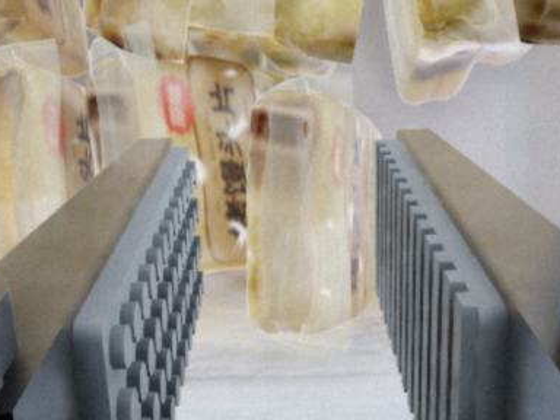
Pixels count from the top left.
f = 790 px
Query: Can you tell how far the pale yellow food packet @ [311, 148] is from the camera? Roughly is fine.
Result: 0.16 metres
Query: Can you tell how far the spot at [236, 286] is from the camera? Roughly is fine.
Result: 0.24 metres
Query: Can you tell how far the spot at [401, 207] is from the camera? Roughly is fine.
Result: 0.08 metres
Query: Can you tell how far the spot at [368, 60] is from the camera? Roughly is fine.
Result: 0.24 metres
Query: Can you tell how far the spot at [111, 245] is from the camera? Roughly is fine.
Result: 0.07 metres
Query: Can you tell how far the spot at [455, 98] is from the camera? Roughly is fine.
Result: 0.23 metres
